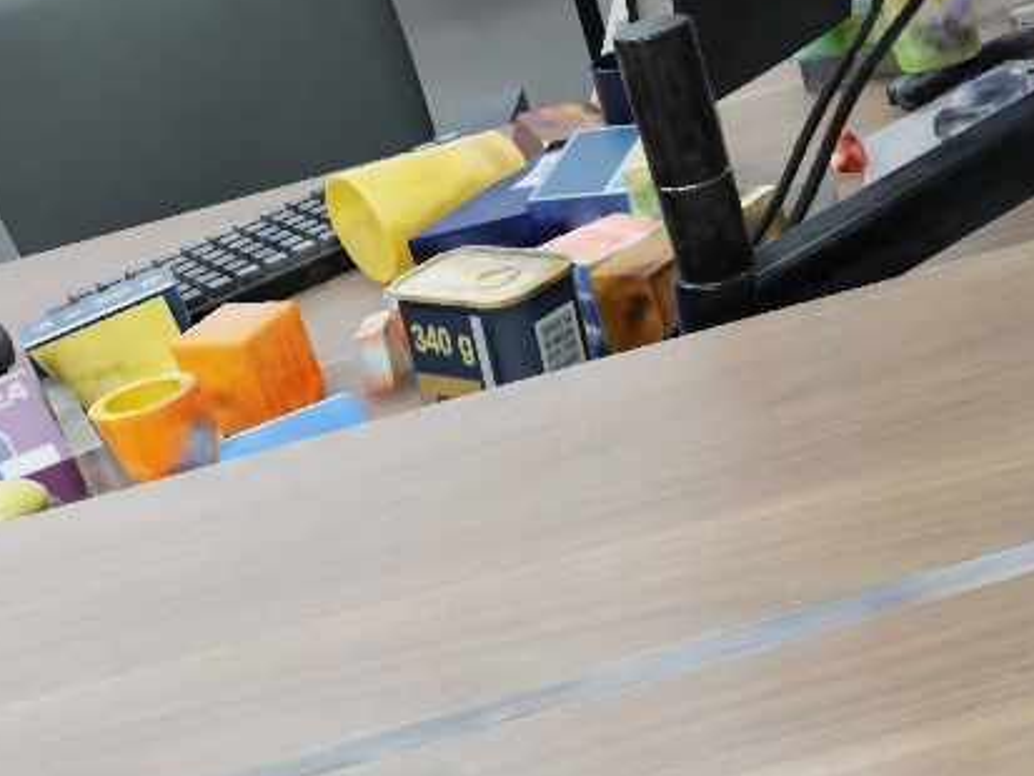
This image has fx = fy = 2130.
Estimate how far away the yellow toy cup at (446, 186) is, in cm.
135.3
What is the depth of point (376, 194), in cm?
129.6
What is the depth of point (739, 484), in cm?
75.1
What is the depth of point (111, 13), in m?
2.024
